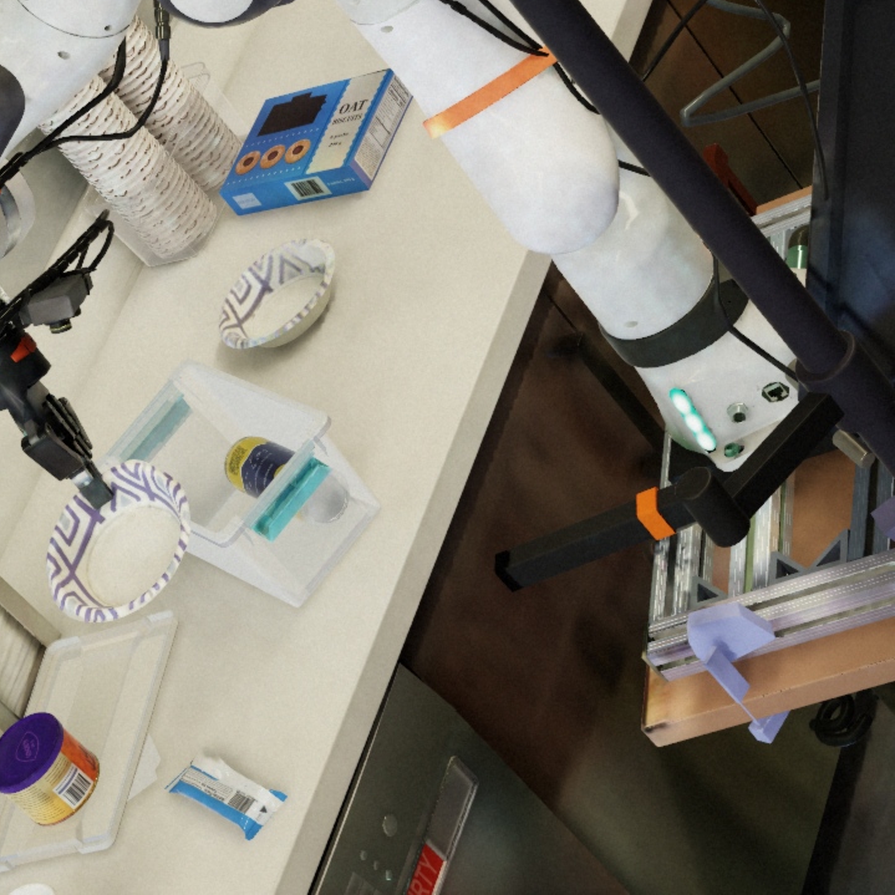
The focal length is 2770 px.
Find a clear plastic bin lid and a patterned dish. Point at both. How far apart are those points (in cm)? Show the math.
Clear plastic bin lid: pixel (128, 697), depth ≈ 267.0 cm
Patterned dish: pixel (143, 552), depth ≈ 246.7 cm
Gap across the image ≈ 15.2 cm
Depth gap = 267.0 - 246.7 = 20.3 cm
Total distance = √(gap across the image² + depth gap²) = √(15.2² + 20.3²) = 25.4 cm
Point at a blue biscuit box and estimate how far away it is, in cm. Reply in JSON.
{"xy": [354, 122], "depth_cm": 304.2}
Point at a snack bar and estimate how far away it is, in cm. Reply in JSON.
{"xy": [238, 797], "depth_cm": 245.1}
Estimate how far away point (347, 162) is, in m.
2.997
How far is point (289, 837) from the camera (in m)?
2.403
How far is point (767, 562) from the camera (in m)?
2.312
